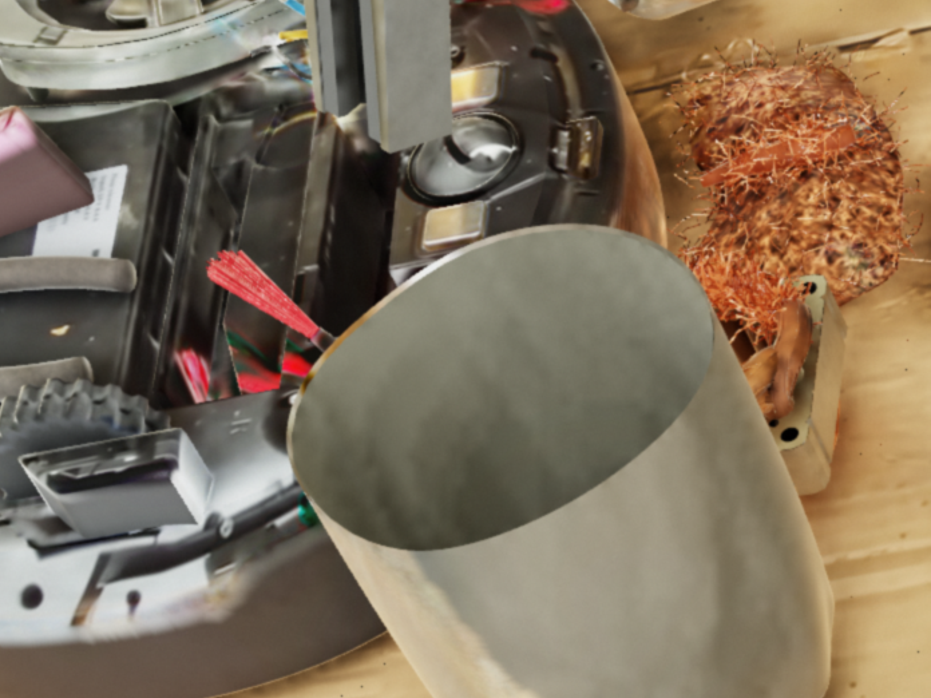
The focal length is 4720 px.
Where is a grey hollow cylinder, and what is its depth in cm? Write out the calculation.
Location: (503, 504)
Edge pixels: (371, 604), (765, 418)
Size in the image = √((765 − 371)² + (604 − 418)²) = 436 px
Actual size ≈ 12.8 cm
Distance from the camera = focal length × actual size / size in the image = 4720 × 12.8 / 436 = 138.6 cm
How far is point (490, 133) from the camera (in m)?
1.598
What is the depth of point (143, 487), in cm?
152.5
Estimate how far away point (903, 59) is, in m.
1.659
